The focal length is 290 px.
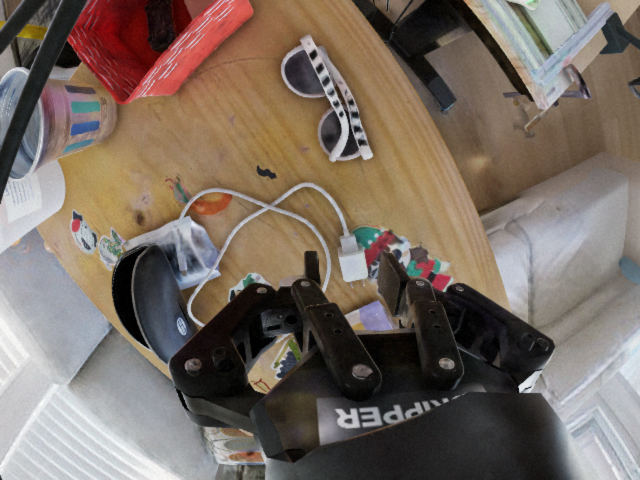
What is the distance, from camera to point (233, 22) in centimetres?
20.0

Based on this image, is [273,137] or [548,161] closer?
[273,137]

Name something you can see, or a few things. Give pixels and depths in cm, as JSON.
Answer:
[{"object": "black spectacle case", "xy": [162, 299], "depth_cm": 25.6}, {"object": "white phone charger", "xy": [353, 272], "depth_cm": 29.0}, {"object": "white charger cable", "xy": [184, 211], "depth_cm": 27.3}, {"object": "sunglasses", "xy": [320, 75], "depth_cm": 22.0}]

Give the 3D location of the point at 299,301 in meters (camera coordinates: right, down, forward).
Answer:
(-0.008, 0.024, 0.112)

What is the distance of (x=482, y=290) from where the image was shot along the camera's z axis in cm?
33.3

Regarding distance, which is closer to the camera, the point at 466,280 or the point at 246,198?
the point at 246,198

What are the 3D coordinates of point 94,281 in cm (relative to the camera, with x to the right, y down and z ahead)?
(-32.1, 5.9, 32.9)

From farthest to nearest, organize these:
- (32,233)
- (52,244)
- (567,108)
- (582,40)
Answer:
(567,108)
(32,233)
(582,40)
(52,244)

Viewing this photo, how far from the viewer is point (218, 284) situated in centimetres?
32.7

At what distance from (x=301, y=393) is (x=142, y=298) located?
9.13 inches

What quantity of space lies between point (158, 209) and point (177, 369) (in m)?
0.268

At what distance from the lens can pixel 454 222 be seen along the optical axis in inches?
11.70

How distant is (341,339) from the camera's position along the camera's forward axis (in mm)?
85

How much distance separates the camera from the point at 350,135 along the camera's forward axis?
0.260m

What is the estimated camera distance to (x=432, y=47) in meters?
0.728

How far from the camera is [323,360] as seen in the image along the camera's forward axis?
0.084 m

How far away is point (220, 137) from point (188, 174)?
0.052 meters

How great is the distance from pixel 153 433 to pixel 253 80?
1.385 m
